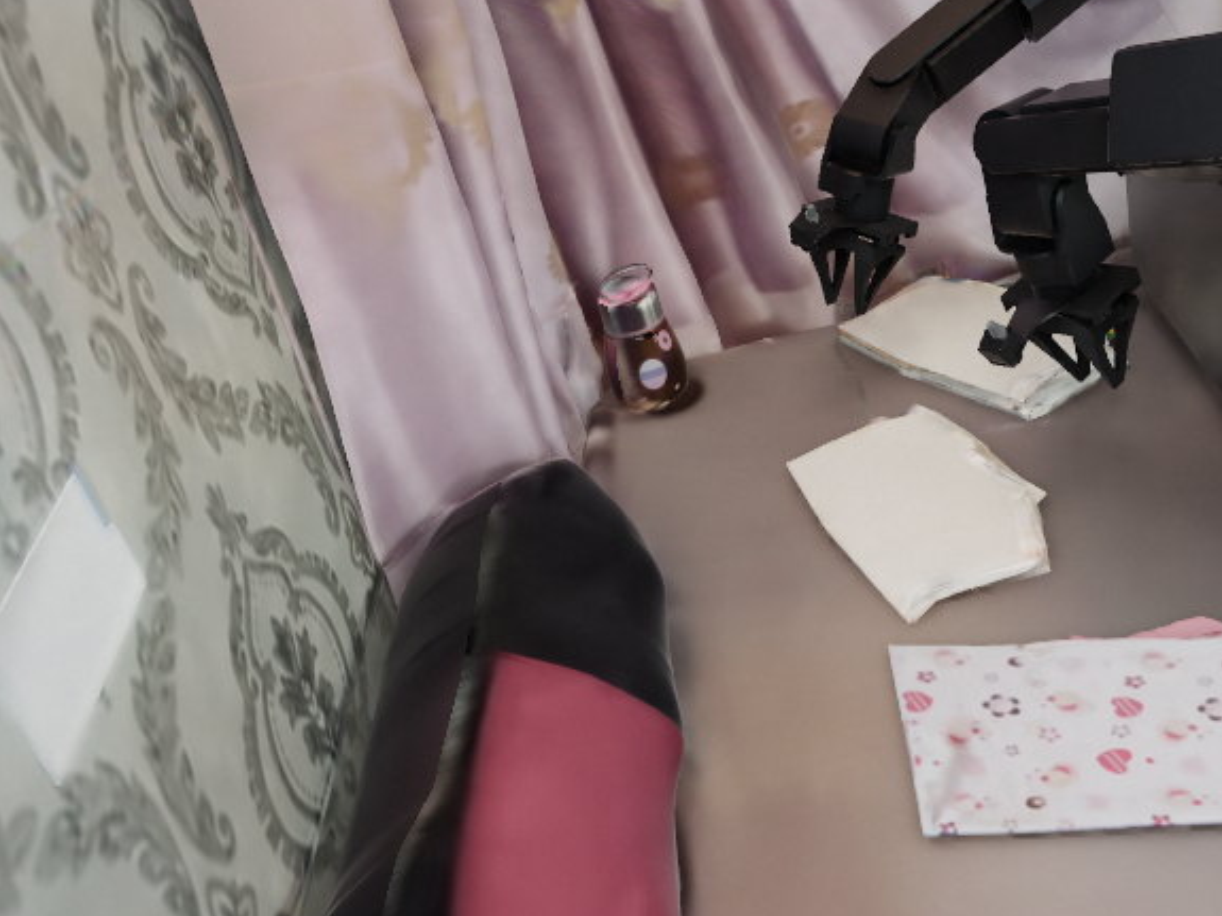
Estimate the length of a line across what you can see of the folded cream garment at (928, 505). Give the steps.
Actual size ≈ 16.8 cm
Endpoints: (841, 547), (1009, 468)
Size in the image = √((1009 - 841)² + (547 - 468)²) = 186 px
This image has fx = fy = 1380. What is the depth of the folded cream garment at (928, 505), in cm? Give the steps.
Distance from the camera = focal length · actual size / size in the image = 1380 · 16.8 / 186 = 124.6 cm
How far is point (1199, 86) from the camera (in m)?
0.892
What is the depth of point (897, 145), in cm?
130.9
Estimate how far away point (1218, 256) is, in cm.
114.4
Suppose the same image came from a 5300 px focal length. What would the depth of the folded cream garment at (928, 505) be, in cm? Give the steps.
Distance from the camera = focal length · actual size / size in the image = 5300 · 16.8 / 186 = 478.7 cm
